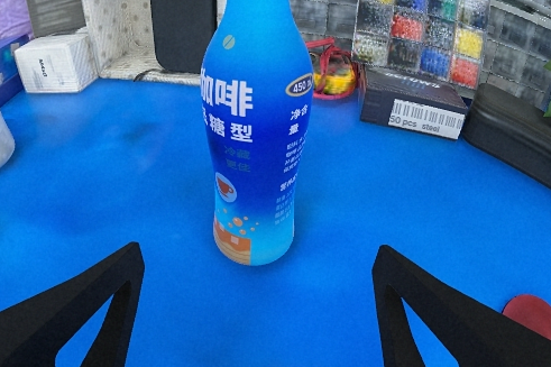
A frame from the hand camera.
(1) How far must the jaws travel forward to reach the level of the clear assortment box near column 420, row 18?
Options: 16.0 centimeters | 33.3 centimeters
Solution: 33.3 centimeters
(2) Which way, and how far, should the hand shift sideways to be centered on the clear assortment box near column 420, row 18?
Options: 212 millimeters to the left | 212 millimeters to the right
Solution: 212 millimeters to the right
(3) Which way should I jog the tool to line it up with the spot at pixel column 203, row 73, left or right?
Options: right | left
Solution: left
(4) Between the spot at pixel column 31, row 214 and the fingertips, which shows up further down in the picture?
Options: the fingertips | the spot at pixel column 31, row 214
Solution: the fingertips
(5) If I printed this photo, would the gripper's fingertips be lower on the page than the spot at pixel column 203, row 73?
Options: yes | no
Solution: yes
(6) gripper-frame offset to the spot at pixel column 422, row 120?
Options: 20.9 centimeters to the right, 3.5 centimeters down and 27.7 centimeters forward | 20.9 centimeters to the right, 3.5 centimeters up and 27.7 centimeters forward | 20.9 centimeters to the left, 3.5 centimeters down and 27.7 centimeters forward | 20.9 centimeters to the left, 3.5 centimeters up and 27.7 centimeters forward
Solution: 20.9 centimeters to the right, 3.5 centimeters down and 27.7 centimeters forward
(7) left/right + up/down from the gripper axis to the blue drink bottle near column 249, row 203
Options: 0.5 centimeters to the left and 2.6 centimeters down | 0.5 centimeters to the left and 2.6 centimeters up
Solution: 0.5 centimeters to the left and 2.6 centimeters down
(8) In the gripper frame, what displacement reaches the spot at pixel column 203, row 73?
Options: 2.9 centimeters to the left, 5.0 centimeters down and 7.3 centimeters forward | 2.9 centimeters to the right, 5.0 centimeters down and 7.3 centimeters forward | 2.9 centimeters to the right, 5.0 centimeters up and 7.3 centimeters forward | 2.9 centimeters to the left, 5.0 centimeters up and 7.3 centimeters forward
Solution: 2.9 centimeters to the left, 5.0 centimeters up and 7.3 centimeters forward
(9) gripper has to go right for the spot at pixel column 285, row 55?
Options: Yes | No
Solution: Yes
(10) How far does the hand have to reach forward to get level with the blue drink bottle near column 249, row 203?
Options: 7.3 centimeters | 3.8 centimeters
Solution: 7.3 centimeters
